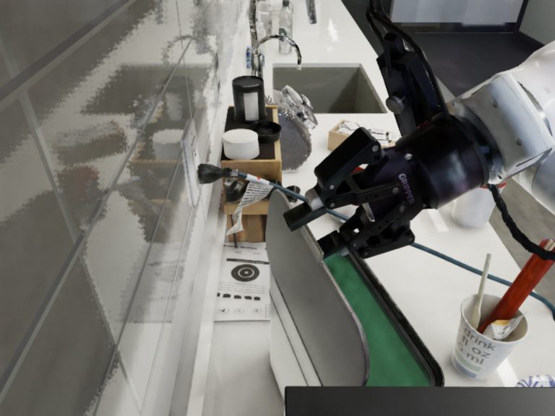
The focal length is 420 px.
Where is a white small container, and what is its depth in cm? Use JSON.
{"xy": [246, 148], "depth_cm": 76.5}
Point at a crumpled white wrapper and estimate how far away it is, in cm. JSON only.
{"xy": [507, 326], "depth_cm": 57.5}
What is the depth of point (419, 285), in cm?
79.7
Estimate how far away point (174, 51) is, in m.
0.54
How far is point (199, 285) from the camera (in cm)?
65.6
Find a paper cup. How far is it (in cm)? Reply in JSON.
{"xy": [481, 349], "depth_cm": 58.8}
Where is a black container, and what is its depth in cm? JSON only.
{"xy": [251, 98], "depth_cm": 87.2}
